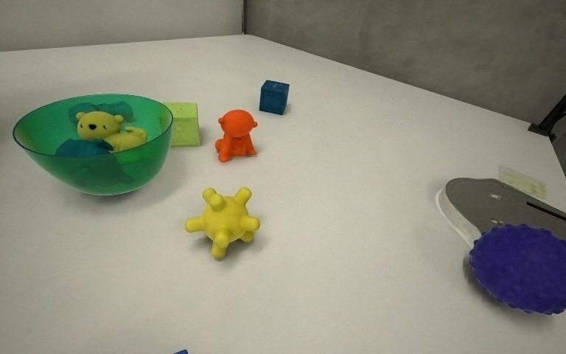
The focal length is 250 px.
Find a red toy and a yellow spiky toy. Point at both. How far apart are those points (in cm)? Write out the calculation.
Red toy: at (239, 141), depth ≈ 39.0 cm
Yellow spiky toy: at (215, 222), depth ≈ 24.0 cm
Offset in the image plane ≈ 9.9 cm
Depth offset = 39.0 - 24.0 = 15.0 cm
Total distance = √(offset in the image plane² + depth offset²) = √(9.9² + 15.0²) = 18.0 cm
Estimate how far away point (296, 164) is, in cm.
41.5
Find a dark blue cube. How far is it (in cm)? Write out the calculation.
Position in the image: (278, 95)
Opposite edges: (270, 112), (276, 81)
Apparent size = √((276 - 270)² + (112 - 81)²) = 32 px
Actual size ≈ 7.0 cm
Distance from the camera = focal length · actual size / apparent size = 250 · 7.0 / 32 = 54.7 cm
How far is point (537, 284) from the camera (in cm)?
21.9
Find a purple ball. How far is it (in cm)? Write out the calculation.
Position in the image: (529, 286)
Opposite edges: (517, 225), (517, 308)
Apparent size = 308 - 225 = 83 px
Actual size ≈ 7.8 cm
Distance from the camera = focal length · actual size / apparent size = 250 · 7.8 / 83 = 23.5 cm
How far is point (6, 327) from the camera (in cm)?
19.2
